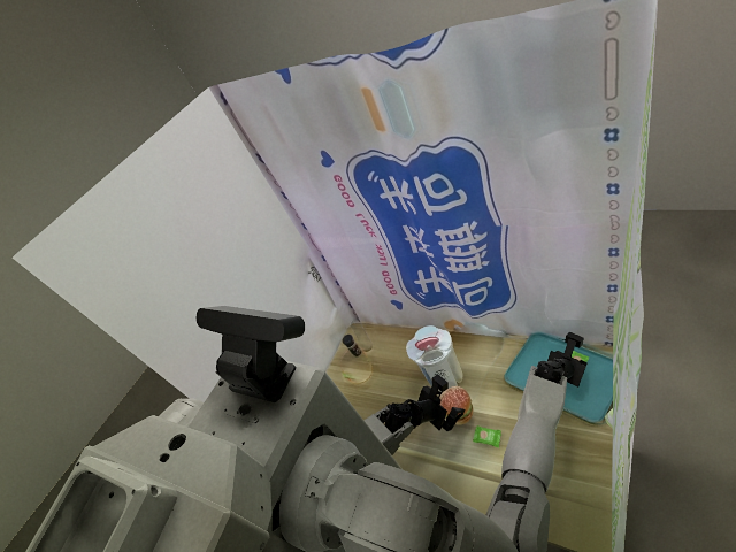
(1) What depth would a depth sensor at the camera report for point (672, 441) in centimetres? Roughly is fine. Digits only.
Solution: 179
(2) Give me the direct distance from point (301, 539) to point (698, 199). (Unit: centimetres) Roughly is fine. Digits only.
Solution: 276
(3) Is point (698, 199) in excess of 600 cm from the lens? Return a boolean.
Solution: false
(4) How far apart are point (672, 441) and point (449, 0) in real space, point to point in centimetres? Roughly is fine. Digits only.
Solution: 222
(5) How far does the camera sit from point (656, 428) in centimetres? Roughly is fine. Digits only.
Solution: 184
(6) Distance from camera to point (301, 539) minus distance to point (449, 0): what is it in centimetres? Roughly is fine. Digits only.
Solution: -162
